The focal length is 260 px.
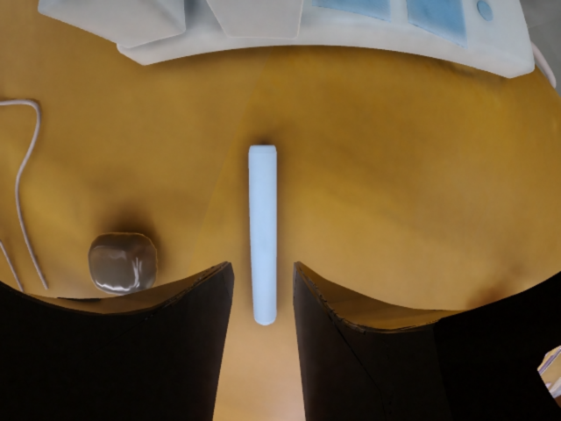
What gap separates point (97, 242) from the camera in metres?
0.120

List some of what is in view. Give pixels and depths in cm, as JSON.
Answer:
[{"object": "blue handle", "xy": [265, 203], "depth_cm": 12.2}]

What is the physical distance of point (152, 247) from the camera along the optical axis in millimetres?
131

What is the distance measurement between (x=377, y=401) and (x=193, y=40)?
128 millimetres

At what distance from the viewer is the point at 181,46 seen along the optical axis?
0.096m

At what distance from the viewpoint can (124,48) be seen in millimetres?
86

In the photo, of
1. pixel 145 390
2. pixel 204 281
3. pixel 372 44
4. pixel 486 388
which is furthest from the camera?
pixel 372 44

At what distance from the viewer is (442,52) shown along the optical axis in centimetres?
9.6

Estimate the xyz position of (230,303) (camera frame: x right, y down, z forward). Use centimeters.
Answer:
(-2.1, 3.9, 10.1)

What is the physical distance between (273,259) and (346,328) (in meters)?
0.101

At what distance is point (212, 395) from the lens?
0.225ft

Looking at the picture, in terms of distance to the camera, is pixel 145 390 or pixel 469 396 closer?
pixel 469 396

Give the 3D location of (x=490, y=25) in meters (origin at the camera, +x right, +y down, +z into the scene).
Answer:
(0.109, -0.096, 0.076)

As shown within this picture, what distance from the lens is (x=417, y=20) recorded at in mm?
80

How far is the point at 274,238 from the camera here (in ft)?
0.427

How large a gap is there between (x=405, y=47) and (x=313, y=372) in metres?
0.140

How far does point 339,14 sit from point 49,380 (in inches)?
5.04

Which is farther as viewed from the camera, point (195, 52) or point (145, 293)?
point (195, 52)
